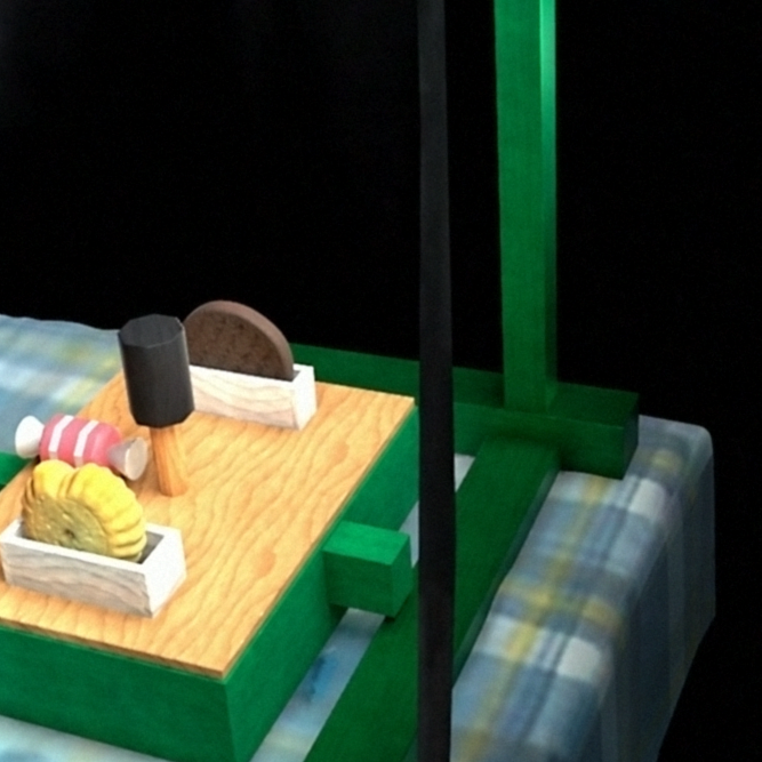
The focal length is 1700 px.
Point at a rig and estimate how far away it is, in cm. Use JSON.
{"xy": [599, 439], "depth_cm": 62.6}
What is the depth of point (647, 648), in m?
0.61
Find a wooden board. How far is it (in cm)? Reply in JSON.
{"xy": [219, 458], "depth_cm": 58.8}
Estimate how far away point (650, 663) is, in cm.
62.3
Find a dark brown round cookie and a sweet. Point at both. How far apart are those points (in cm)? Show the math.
Dark brown round cookie: at (210, 345), depth ≈ 59.9 cm
Sweet: at (80, 435), depth ≈ 57.3 cm
Offset across the image ≈ 5.2 cm
Depth offset = 59.9 - 57.3 = 2.6 cm
Distance = √(offset across the image² + depth offset²) = √(5.2² + 2.6²) = 5.8 cm
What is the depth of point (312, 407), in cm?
60.5
